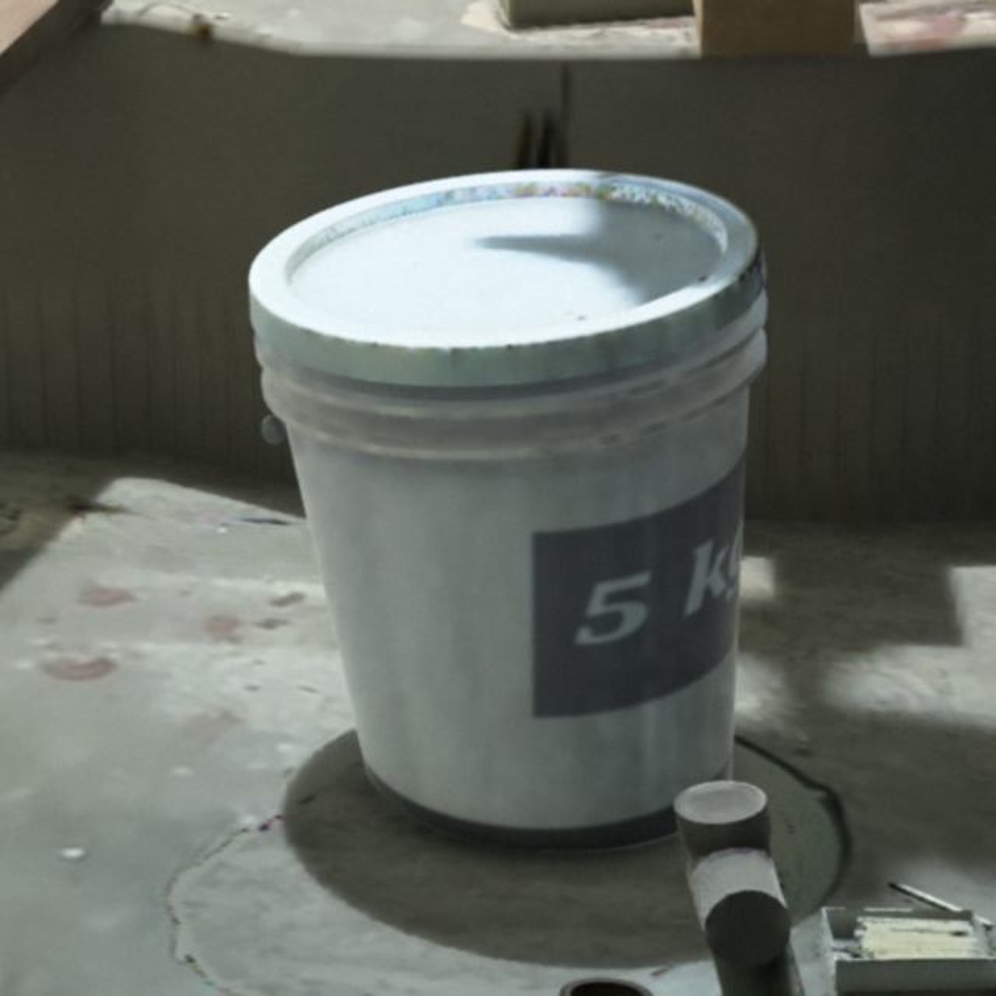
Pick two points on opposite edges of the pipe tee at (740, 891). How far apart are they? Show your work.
Physical size ≈ 2.7 cm
Edges: (694, 901), (779, 884)
Apparent size = √((779 − 694)² + (901 − 884)²) = 87 px
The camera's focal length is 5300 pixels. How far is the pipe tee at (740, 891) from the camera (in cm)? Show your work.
Depth = focal length × physical size ÷ apparent size = 5300 × 2.7 ÷ 87 = 164.5 cm
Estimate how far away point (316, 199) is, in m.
2.023
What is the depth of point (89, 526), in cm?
204.3
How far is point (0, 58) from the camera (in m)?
1.947
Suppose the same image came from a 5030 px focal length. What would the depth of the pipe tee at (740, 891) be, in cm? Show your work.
Depth = focal length × physical size ÷ apparent size = 5030 × 2.7 ÷ 87 = 156.1 cm
